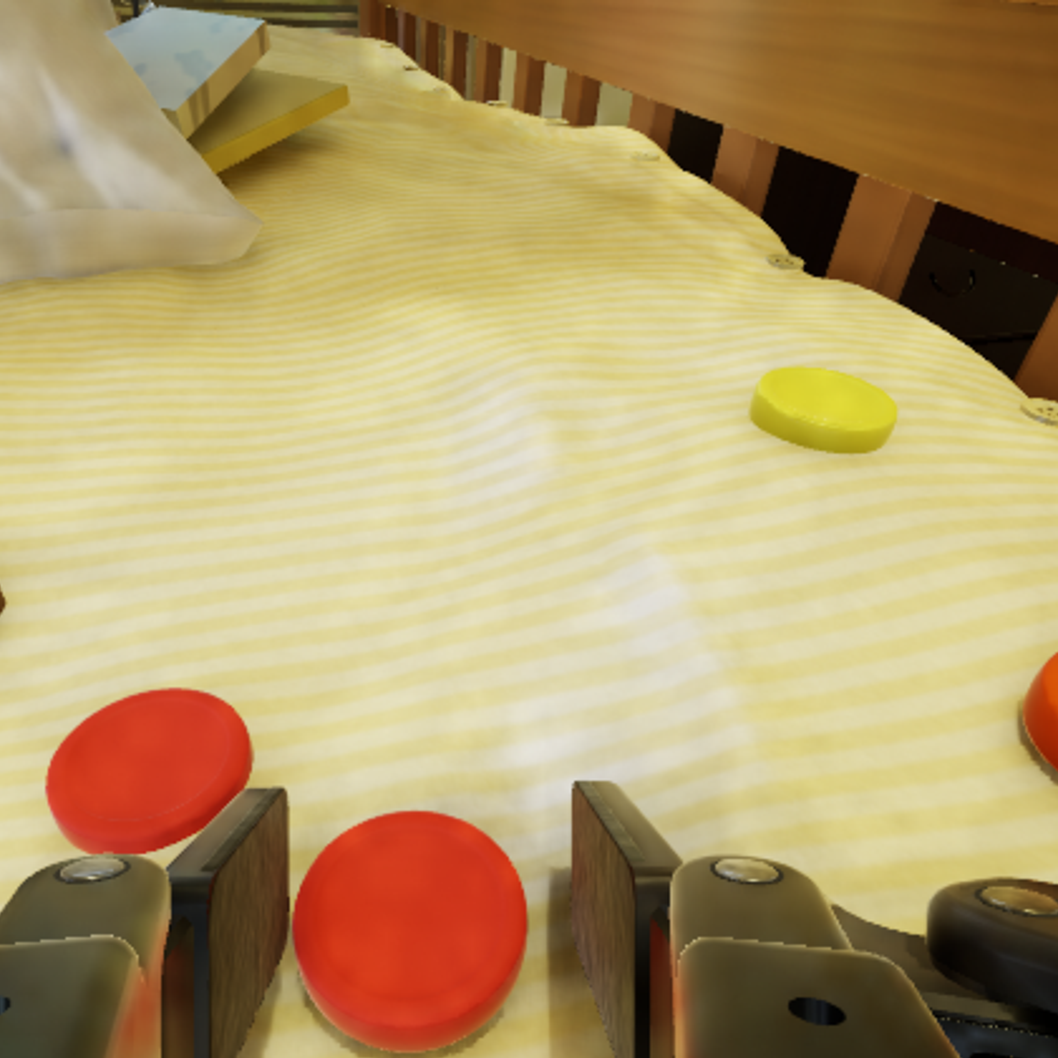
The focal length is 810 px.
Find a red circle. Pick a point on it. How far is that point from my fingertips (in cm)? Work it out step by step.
Where the fingertips would meet: pixel (430, 852), depth ≈ 11.2 cm
Red circle: pixel (452, 895), depth ≈ 11.2 cm
Forward = object depth - fingertip depth = 11.2 - 11.2 = 0.0 cm
Right of the fingertips ≈ 0.3 cm
Down from the fingertips ≈ 0.6 cm
Straight-line distance = √(forward² + right² + down²) = √(0.0² + 0.3² + 0.6²) = 0.7 cm
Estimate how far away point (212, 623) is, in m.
0.16
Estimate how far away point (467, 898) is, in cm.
11.1
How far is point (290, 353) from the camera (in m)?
0.24
